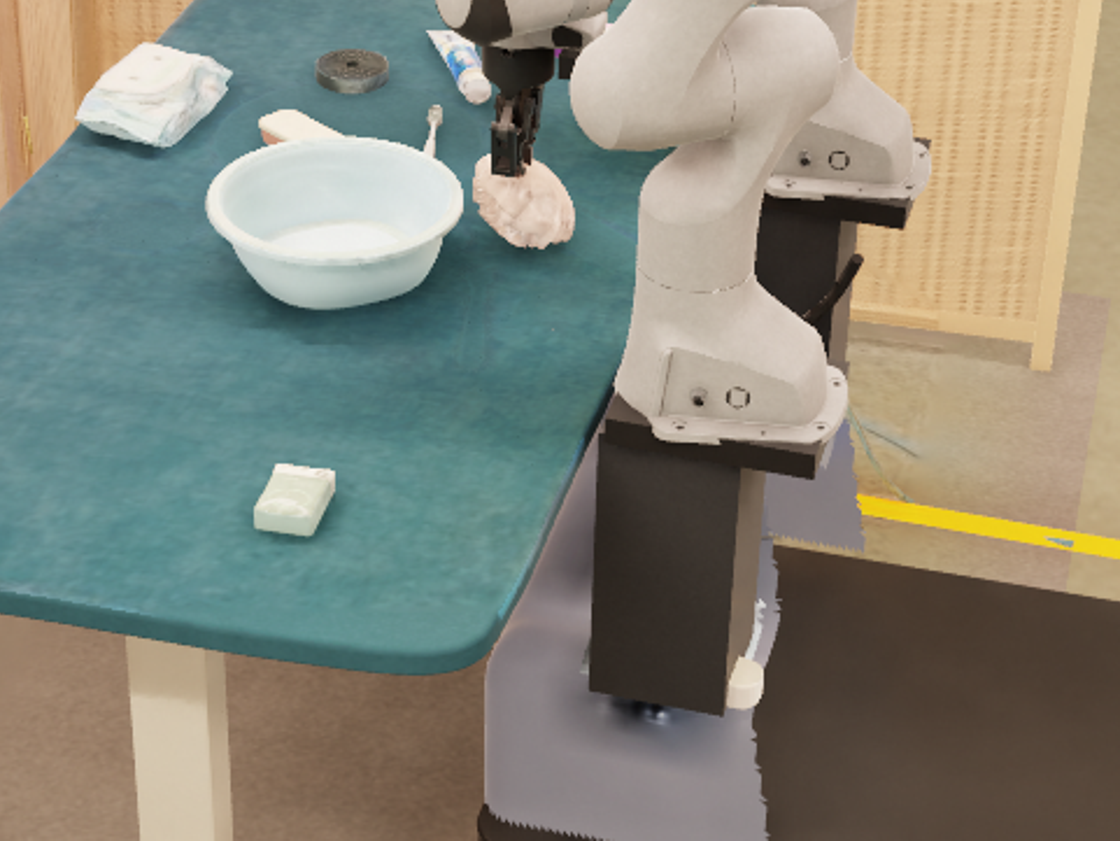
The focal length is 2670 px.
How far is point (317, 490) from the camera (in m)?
2.39
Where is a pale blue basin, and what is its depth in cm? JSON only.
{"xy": [285, 227], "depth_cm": 283.1}
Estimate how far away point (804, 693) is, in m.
3.09
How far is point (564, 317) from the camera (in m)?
2.72
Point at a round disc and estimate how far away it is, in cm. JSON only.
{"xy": [341, 71], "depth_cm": 313.3}
